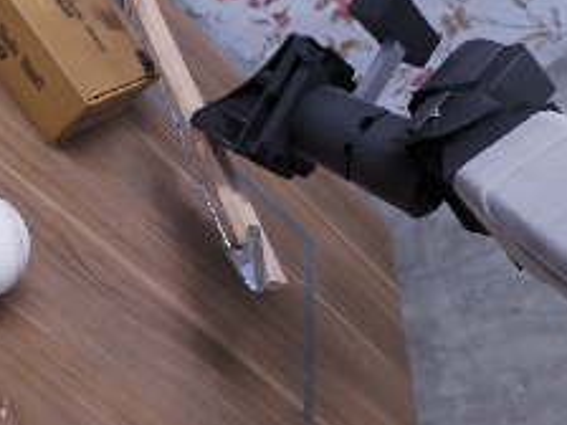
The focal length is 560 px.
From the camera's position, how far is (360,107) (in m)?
0.410

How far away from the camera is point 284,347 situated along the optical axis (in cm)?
65.0

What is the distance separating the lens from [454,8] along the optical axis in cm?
91.2

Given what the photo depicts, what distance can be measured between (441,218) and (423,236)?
4.2cm

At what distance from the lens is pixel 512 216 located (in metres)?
0.266

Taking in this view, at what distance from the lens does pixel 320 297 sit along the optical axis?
30.40 inches

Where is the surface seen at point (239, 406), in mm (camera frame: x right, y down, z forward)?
(-45, 180, 542)

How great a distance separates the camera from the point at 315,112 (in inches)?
16.43

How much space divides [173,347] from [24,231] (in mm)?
206

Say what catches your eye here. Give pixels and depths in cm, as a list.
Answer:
- wooden hanger (244, 223): 45.2 cm

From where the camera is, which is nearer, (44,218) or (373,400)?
(44,218)

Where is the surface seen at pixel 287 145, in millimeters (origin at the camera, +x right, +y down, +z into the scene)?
(0, -51, 440)

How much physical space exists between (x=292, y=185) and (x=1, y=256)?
0.584 m

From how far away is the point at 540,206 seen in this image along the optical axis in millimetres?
260

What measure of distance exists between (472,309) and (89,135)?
0.612 metres

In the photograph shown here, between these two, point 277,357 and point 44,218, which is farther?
point 277,357

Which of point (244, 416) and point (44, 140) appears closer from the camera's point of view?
point (44, 140)

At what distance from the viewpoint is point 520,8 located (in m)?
0.918
